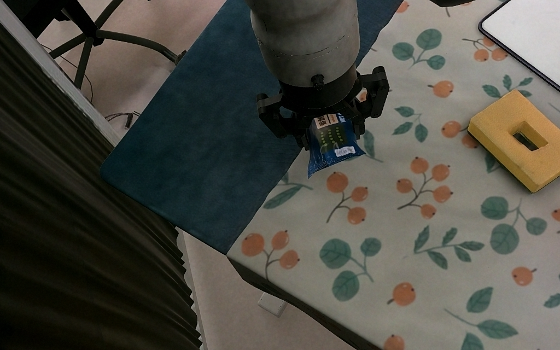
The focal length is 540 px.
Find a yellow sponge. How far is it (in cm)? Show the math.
Pixel: (494, 133)
Endpoints: (499, 163), (545, 116)
Size in the image = sqrt((545 - 499)**2 + (163 - 116)**2) = 66 px
Actual size ~ 7.4 cm
Distance = focal length * actual size / size in the image = 540 * 7.4 / 66 = 60.5 cm
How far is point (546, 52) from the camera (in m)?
0.698
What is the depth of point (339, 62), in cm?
45.3
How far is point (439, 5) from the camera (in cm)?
39.7
